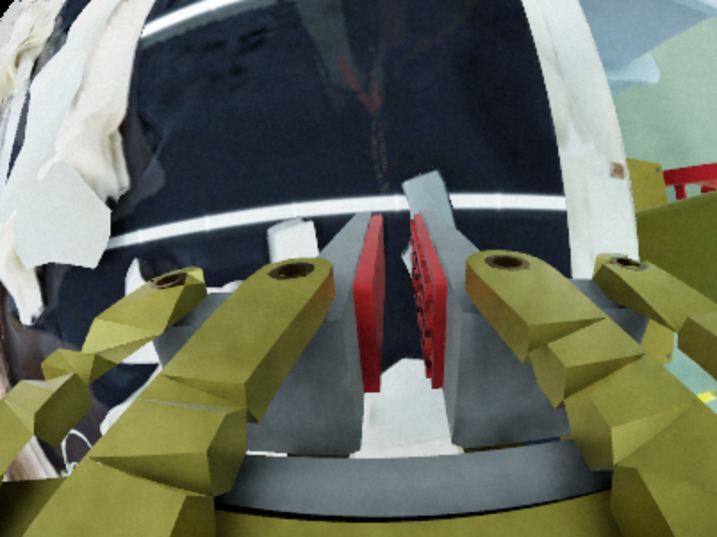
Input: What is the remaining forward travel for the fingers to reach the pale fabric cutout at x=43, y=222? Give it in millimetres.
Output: 25mm
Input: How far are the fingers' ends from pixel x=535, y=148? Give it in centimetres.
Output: 9.6cm
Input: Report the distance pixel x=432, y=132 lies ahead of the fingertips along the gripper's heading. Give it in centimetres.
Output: 6.2cm
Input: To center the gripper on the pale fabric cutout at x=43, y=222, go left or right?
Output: left
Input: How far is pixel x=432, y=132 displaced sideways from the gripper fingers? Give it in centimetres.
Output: right by 1.7cm
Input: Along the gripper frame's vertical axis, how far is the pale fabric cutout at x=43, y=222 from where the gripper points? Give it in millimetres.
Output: up by 25mm
